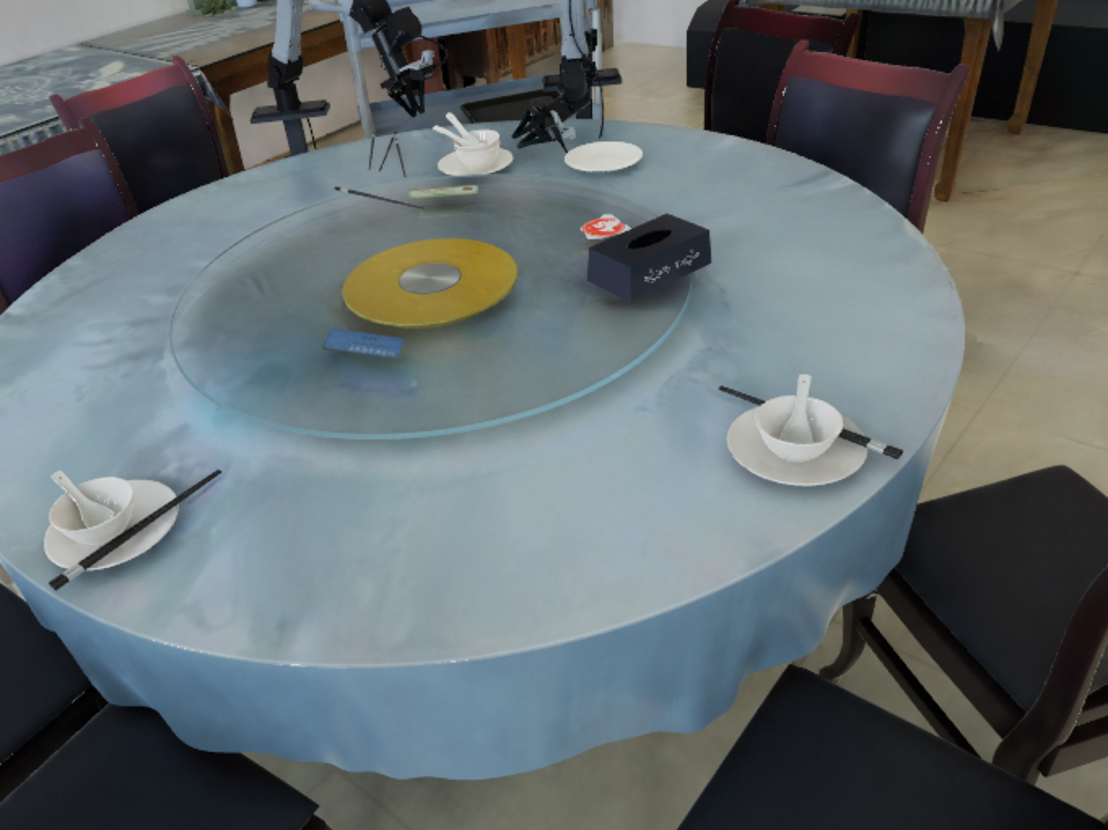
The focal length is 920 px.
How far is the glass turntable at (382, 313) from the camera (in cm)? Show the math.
Physical size ≈ 77.1 cm
Edges: (166, 344), (592, 283)
Apparent size = sqrt((592 - 166)^2 + (344 - 283)^2) = 430 px
Depth = focal length * physical size / apparent size = 920 * 77.1 / 430 = 165.0 cm
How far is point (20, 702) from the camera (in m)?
1.45
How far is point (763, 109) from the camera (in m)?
2.70
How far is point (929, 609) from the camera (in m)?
1.45
